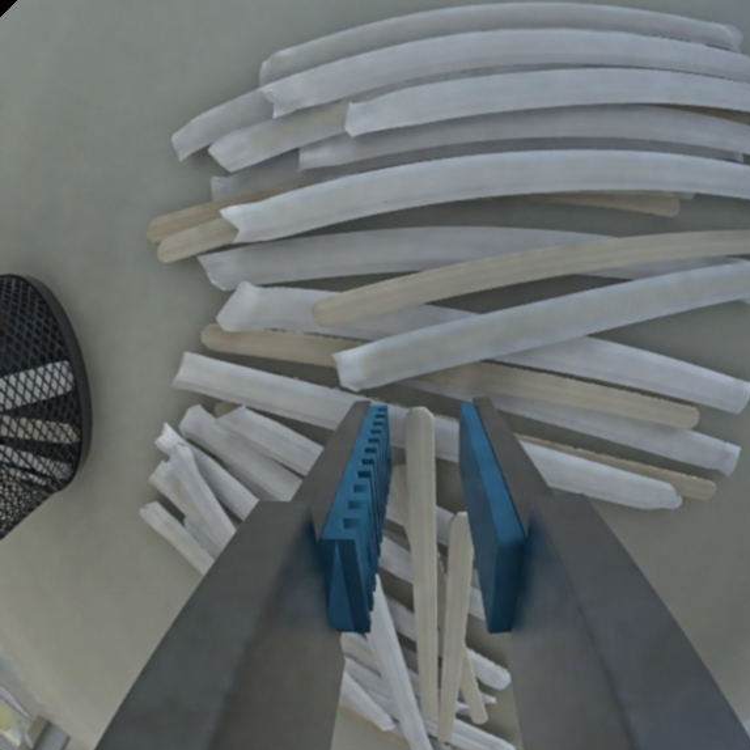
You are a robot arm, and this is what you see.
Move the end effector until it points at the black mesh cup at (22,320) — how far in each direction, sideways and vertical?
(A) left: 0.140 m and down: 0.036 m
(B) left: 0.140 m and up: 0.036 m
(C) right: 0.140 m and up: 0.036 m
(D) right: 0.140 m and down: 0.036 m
(B)
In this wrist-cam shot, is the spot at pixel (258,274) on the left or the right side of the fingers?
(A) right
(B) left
(B)
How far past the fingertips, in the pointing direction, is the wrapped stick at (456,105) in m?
0.006 m
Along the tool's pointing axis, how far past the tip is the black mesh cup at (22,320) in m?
0.012 m
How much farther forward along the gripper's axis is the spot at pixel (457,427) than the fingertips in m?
0.008 m
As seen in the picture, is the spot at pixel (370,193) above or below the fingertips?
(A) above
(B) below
(A)
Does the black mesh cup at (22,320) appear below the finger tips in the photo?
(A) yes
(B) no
(B)
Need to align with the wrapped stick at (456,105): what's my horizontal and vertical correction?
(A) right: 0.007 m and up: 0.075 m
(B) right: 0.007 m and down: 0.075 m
(A)
